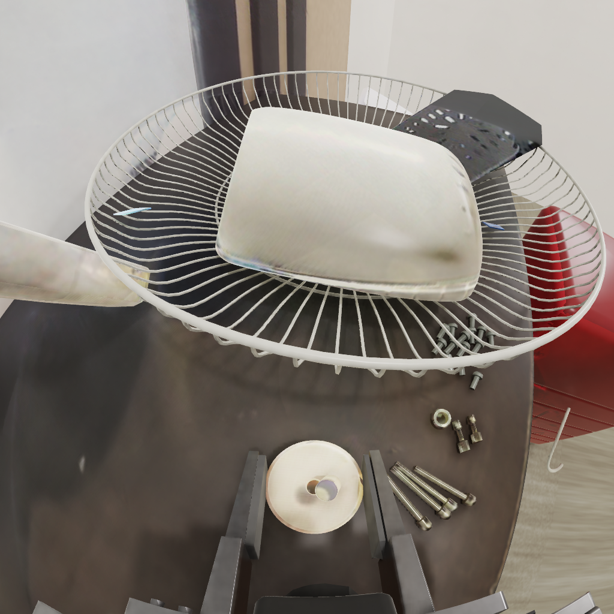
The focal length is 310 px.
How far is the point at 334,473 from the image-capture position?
11.3cm

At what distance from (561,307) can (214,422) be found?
0.215 m

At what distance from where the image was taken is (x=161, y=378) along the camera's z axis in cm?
18.1

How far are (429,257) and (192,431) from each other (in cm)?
16.4

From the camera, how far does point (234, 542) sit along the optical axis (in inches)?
2.84

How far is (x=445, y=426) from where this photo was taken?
16.1 cm

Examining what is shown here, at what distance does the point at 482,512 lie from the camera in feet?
0.429

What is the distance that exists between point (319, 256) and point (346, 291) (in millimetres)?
75

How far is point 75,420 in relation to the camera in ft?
0.520

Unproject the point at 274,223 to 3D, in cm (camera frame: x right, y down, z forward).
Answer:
(-1.7, -4.4, 15.7)

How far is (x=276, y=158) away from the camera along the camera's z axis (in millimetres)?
168

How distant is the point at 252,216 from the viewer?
159mm

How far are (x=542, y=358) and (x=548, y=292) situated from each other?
122 millimetres

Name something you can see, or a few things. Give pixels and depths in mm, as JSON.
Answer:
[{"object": "cream disc", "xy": [300, 496], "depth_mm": 108}, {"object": "cream motor cover", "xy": [307, 210], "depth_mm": 155}, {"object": "white wire fan guard", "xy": [125, 277], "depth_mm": 111}, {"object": "long screw", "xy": [445, 515], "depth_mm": 128}]

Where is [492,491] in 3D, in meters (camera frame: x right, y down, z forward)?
(0.111, 0.111, 0.137)

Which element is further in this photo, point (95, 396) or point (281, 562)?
point (95, 396)

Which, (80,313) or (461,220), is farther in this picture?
(80,313)

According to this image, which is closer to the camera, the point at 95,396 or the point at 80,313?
the point at 95,396
